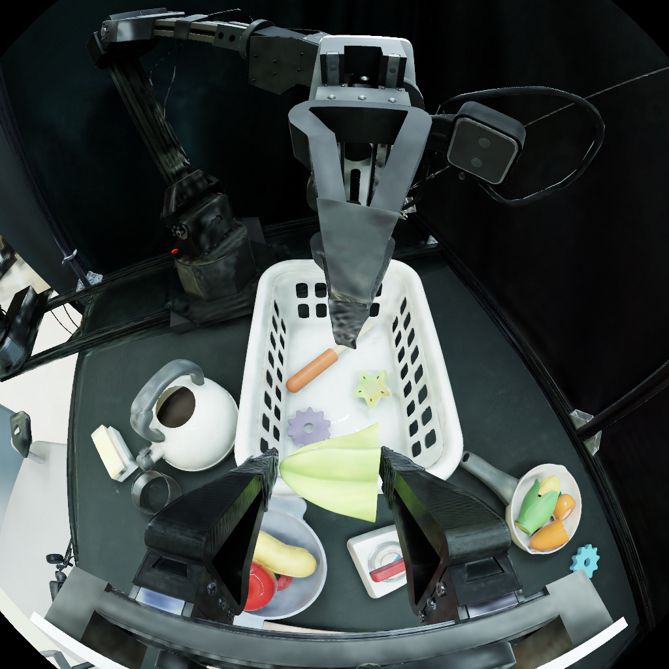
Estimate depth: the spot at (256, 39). 16.2 centimeters.
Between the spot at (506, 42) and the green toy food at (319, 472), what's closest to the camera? The green toy food at (319, 472).
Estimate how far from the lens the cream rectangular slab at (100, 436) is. 29.7 centimeters.
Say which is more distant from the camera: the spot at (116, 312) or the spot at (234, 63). The spot at (116, 312).
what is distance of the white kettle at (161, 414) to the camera 35.2 centimeters.
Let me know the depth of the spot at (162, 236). 53.6 centimeters.
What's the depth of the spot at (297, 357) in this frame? 41.4 centimeters.
